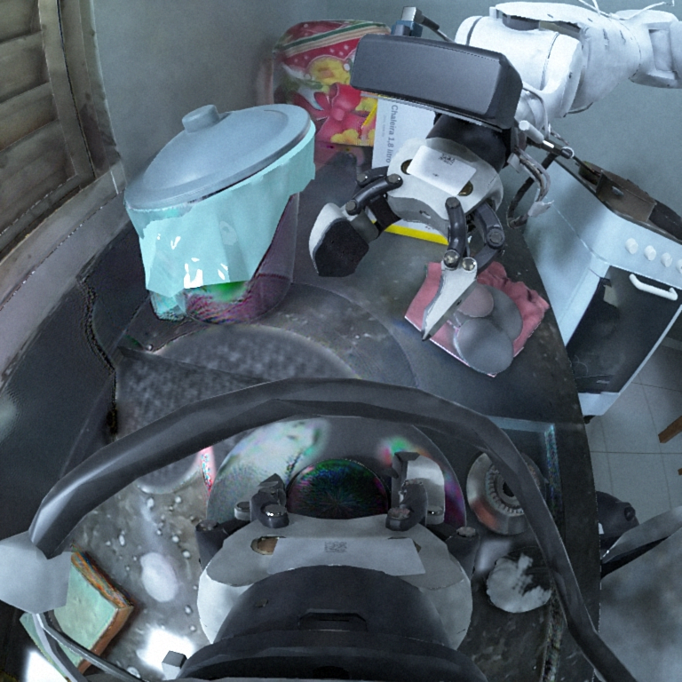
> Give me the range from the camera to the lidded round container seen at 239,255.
Approx. 246 millimetres
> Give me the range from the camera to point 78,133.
Approx. 227 millimetres
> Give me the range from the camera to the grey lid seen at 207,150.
Approx. 221 millimetres
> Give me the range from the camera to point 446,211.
Approx. 185 millimetres
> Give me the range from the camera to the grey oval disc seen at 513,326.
Approx. 351 millimetres
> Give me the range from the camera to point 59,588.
Approx. 29 millimetres
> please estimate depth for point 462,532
Approx. 107 millimetres
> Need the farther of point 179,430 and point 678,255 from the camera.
Point 678,255
